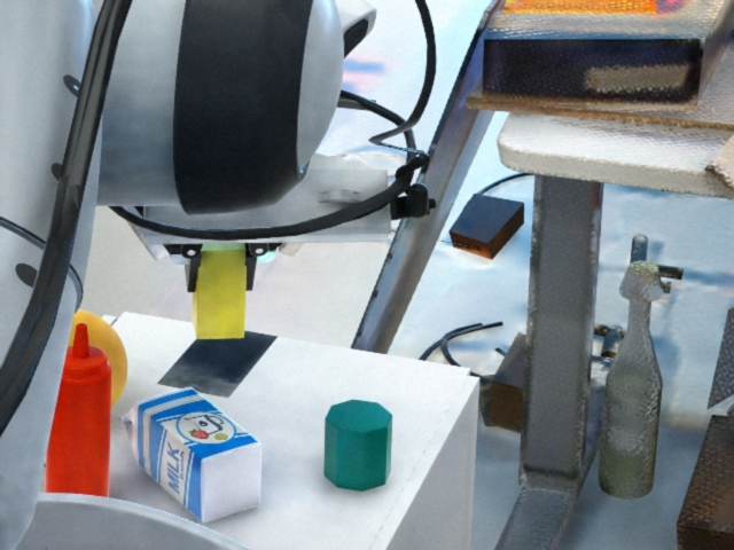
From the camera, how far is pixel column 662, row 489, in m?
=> roughly 2.99 m
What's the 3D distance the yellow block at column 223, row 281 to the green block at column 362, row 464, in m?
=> roughly 0.16 m
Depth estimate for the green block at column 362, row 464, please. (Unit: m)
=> roughly 1.37 m
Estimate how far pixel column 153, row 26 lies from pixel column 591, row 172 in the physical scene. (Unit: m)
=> roughly 1.70 m
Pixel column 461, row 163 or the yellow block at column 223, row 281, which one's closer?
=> the yellow block at column 223, row 281
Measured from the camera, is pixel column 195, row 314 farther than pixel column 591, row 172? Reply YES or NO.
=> NO
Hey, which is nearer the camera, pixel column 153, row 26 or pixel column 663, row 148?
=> pixel column 153, row 26
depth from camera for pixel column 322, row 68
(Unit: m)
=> roughly 0.79 m
